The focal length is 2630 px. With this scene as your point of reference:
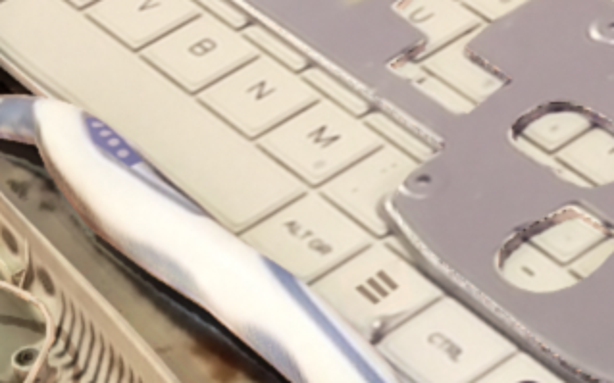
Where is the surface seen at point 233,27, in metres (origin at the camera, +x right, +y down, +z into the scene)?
(-0.013, -0.028, 0.456)

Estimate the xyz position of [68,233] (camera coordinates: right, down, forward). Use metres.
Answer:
(-0.039, 0.007, 0.436)

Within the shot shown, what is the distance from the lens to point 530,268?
40.1 centimetres

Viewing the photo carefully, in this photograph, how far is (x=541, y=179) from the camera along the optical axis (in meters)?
0.41

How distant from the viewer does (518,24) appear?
44.3 centimetres

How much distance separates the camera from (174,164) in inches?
16.96

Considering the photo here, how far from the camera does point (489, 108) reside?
42.8cm

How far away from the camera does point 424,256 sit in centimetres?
40.6

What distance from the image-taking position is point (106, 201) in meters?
0.42

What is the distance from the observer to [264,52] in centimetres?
45.0

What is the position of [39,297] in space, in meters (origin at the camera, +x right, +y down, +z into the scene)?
(-0.041, 0.016, 0.411)

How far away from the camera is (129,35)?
1.503 ft
